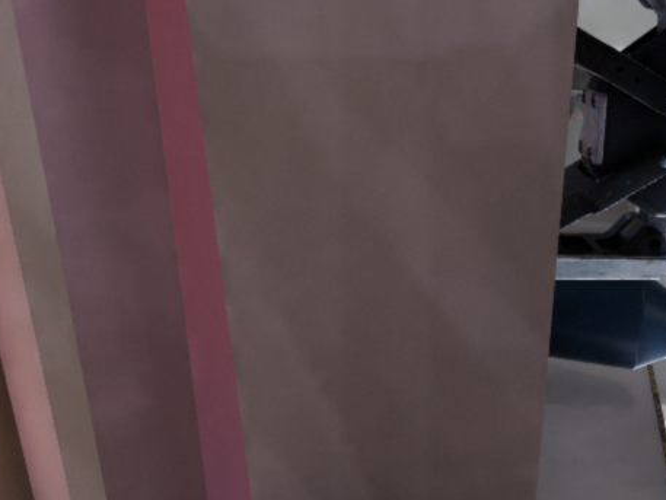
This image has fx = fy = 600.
Can you tell how far the spot at pixel (656, 290) is from the camera? No need to be exact. Answer: 80 cm
Can you tell how far the spot at pixel (662, 293) is from the camera? No need to be exact. Answer: 80 cm
Can you tell how far the spot at pixel (353, 34) is from the camera? No need to be exact. Answer: 4 cm
Can you tell how far the spot at pixel (270, 470) is from the camera? No need to be exact. Answer: 7 cm
Can you tell how far the spot at pixel (298, 384) is from the camera? No need to be exact. Answer: 6 cm
